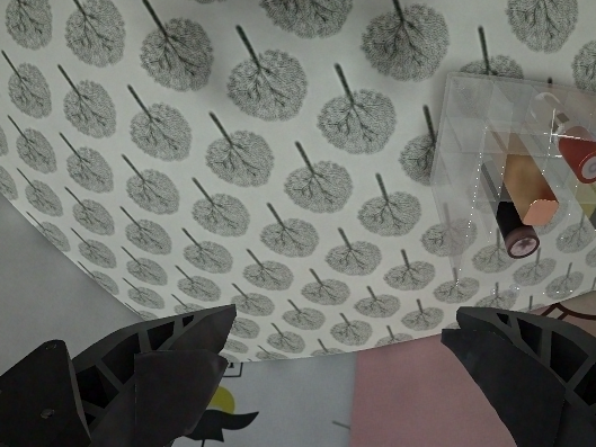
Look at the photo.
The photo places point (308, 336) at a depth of 433 mm.
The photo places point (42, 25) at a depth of 178 mm.
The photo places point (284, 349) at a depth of 460 mm.
